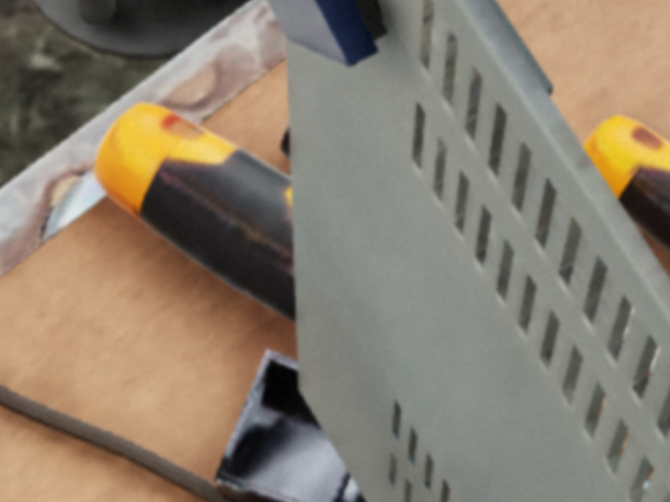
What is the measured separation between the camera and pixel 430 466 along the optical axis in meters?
0.450

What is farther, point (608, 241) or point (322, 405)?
point (322, 405)

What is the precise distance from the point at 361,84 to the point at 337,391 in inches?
5.79

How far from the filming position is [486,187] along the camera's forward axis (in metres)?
0.320

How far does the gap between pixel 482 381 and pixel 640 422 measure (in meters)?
0.067

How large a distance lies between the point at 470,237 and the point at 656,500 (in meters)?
0.040

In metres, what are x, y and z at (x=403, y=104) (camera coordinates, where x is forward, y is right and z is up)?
(0.337, 0.008, 0.017)

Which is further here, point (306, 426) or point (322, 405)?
point (306, 426)

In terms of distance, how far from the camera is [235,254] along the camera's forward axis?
25.70 inches

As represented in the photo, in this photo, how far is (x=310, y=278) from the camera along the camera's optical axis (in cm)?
45.8

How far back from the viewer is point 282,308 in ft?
2.153

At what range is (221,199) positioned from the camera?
2.142 ft

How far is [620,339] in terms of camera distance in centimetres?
30.7

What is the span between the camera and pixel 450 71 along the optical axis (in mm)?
312

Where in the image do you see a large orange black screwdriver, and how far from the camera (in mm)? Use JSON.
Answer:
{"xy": [227, 215], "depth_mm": 652}

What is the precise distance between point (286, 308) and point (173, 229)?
3.2 cm

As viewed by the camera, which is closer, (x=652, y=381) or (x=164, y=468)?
(x=652, y=381)

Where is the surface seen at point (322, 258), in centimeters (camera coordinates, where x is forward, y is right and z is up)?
(43.9, -0.2, -0.1)
